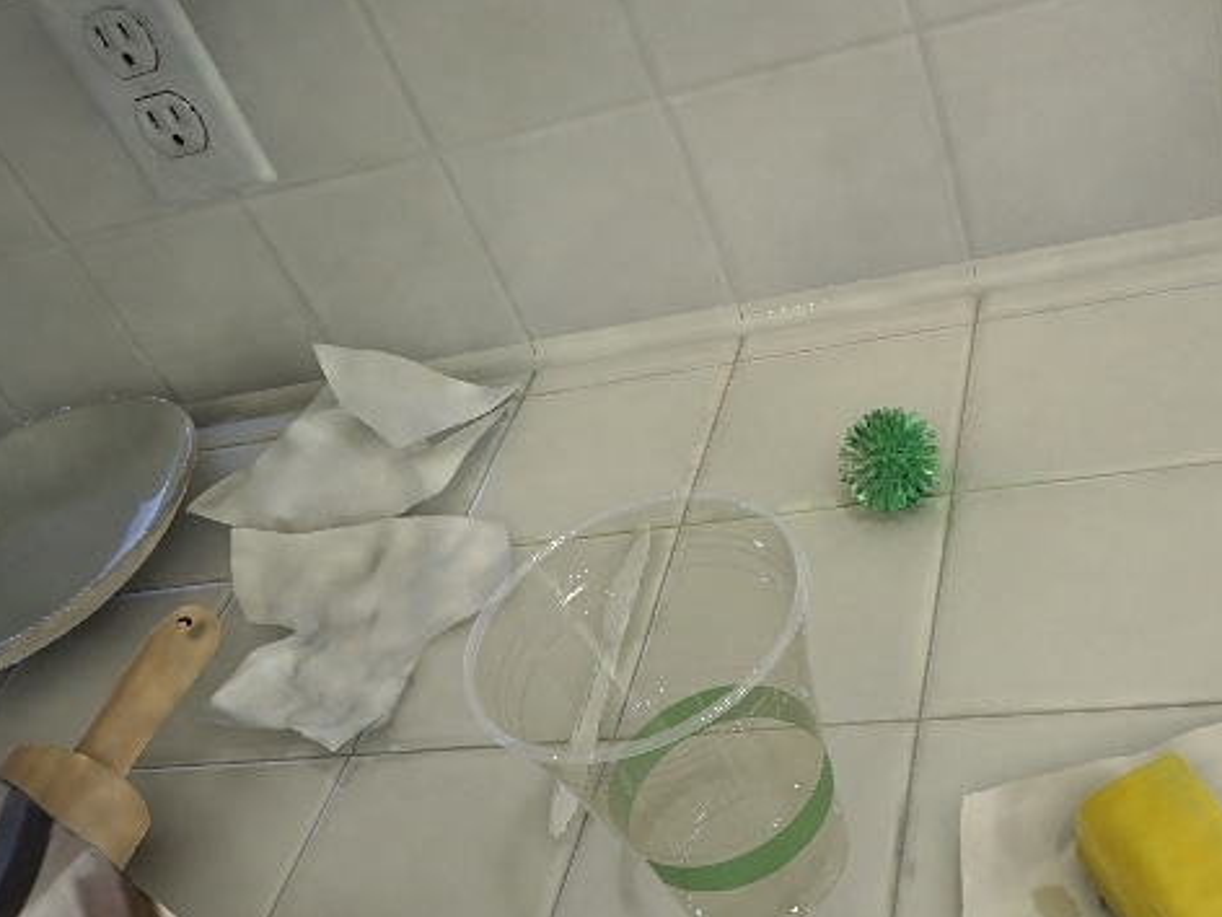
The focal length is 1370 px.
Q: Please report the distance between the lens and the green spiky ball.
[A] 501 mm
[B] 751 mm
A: A
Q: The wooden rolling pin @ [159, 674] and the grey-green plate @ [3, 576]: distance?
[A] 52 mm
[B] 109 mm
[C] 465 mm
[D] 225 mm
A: D
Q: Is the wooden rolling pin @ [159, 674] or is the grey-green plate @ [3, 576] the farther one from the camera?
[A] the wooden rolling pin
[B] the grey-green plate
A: B
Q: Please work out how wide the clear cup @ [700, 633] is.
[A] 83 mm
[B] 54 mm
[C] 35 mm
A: A
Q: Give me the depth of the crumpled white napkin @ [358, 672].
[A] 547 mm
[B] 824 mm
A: A
